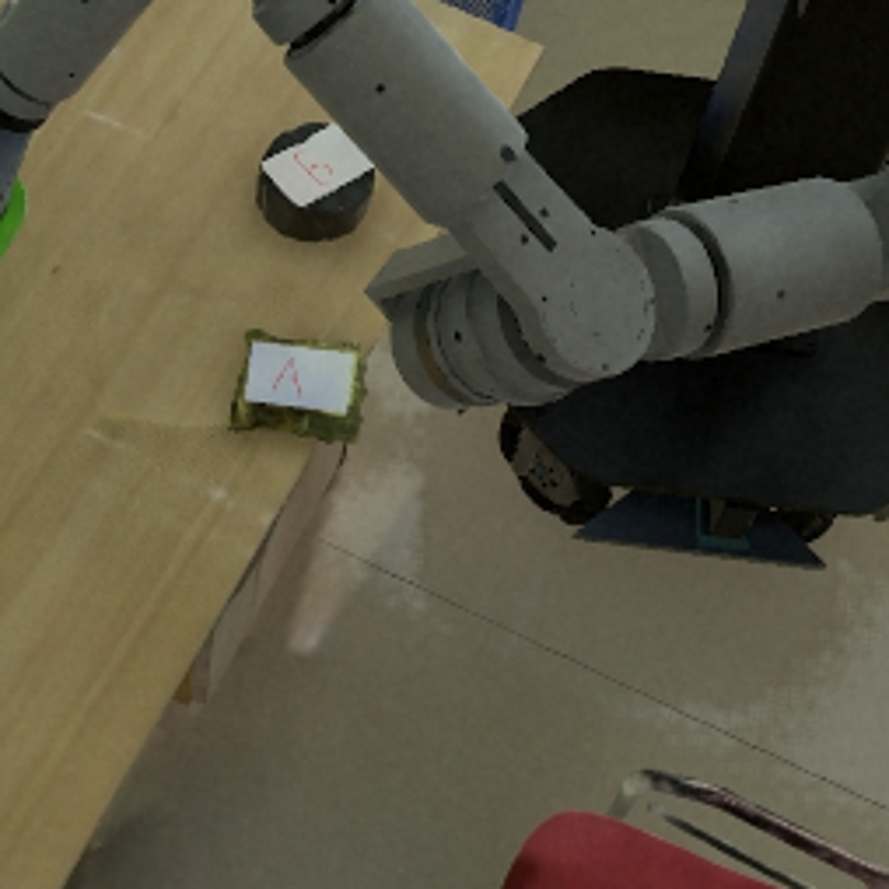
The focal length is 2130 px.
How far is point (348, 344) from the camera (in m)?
1.563
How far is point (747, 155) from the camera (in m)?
1.917
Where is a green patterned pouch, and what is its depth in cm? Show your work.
Pixel: (323, 411)
Endpoints: (238, 380), (367, 394)
Size in pixels = sqrt((367 - 238)**2 + (394 - 380)**2) = 130 px
Physical size ~ 9.4 cm
Distance from the camera = focal length * physical size / size in pixels = 2130 * 9.4 / 130 = 154.0 cm
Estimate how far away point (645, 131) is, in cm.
229.2
